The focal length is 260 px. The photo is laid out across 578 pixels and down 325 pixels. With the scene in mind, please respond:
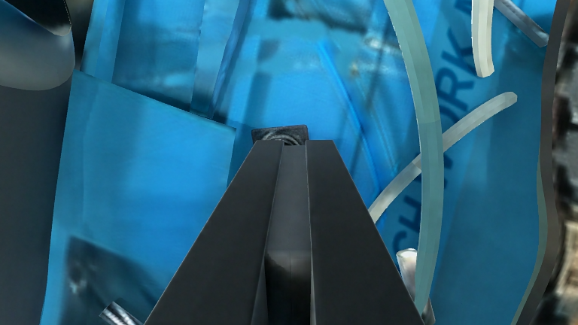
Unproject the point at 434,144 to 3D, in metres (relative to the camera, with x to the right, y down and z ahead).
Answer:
(0.035, -0.004, 0.061)

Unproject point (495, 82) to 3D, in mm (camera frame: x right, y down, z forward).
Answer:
(63, -24, 78)

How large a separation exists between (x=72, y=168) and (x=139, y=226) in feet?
0.080

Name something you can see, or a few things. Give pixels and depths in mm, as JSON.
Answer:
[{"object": "thin metal screwdriver", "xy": [519, 22], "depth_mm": 74}, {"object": "grey-green cable", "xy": [406, 18], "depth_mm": 55}]

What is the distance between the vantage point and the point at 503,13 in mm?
75

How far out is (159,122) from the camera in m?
0.069

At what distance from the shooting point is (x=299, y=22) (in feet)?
0.258

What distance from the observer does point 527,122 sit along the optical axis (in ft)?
0.256

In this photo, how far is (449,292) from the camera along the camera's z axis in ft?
0.269

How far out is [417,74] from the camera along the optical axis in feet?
0.189

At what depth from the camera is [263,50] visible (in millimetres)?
80

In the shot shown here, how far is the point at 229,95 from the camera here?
0.081 m

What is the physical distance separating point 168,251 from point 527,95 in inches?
4.59

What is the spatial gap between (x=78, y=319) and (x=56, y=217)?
0.034 m

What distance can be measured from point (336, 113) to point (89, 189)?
0.247ft
